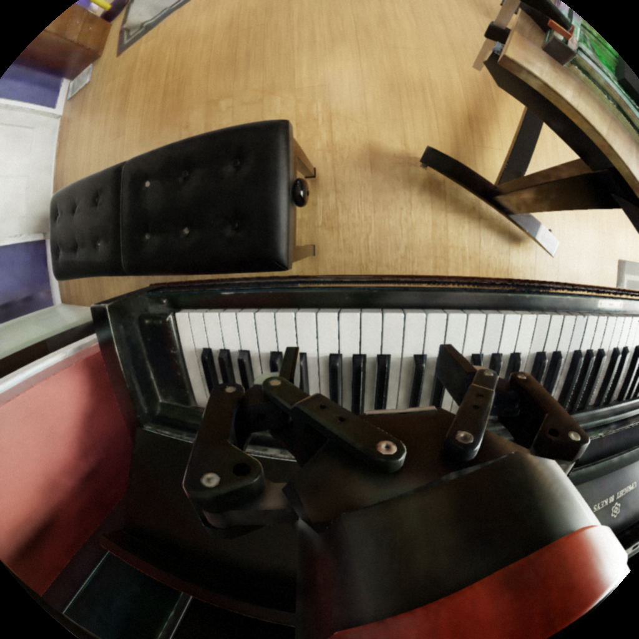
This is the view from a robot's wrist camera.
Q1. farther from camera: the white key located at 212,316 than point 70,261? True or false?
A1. false

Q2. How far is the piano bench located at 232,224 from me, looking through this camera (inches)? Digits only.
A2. 21.8

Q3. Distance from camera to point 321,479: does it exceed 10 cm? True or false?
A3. false

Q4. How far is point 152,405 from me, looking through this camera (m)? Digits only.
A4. 0.356

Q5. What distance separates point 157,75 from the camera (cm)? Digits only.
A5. 86.9

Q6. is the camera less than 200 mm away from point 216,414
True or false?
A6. true

